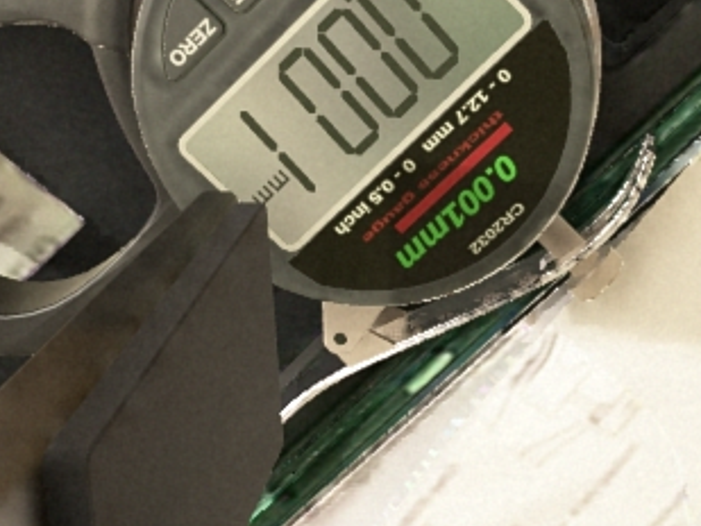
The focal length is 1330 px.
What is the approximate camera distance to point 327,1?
15.4cm

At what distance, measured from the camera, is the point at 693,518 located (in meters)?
0.207

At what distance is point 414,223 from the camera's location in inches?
6.38

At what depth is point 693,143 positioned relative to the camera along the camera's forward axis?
0.585 ft

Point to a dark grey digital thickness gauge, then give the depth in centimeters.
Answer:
(448, 80), 15.5 centimeters

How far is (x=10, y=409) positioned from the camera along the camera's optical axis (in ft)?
0.324

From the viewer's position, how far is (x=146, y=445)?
0.105 metres

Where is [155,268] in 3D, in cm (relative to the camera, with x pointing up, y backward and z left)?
(0.0, -12.2, 1.7)

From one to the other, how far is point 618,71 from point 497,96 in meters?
0.030

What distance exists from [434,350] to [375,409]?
13 mm

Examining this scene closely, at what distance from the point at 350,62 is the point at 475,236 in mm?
26

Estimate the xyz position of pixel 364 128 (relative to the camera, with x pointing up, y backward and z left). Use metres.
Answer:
(0.016, -0.159, -0.002)

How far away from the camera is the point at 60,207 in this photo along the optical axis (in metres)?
0.209

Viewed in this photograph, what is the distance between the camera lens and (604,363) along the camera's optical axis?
0.197 metres

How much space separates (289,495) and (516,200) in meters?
0.071
